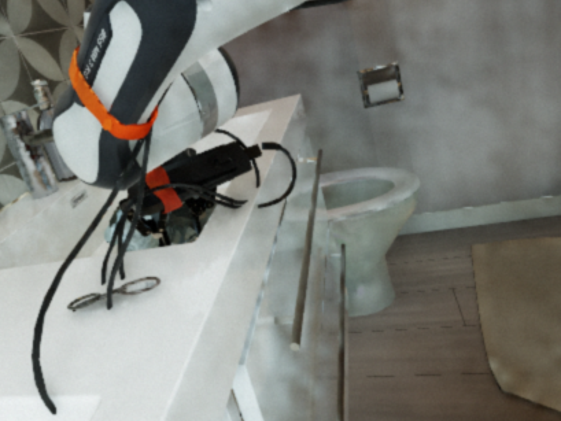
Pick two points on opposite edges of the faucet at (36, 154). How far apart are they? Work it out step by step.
Physical size ≈ 11.7 cm
Opposite edges: (27, 133), (54, 193)
Apparent size = √((54 − 27)² + (193 − 133)²) = 66 px
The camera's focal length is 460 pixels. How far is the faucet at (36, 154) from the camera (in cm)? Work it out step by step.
Depth = focal length × physical size ÷ apparent size = 460 × 11.7 ÷ 66 = 81.5 cm
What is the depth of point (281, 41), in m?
1.87
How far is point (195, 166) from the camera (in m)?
0.52
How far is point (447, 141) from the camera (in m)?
1.85
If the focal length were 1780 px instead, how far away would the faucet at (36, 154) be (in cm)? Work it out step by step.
Depth = focal length × physical size ÷ apparent size = 1780 × 11.7 ÷ 66 = 315.5 cm
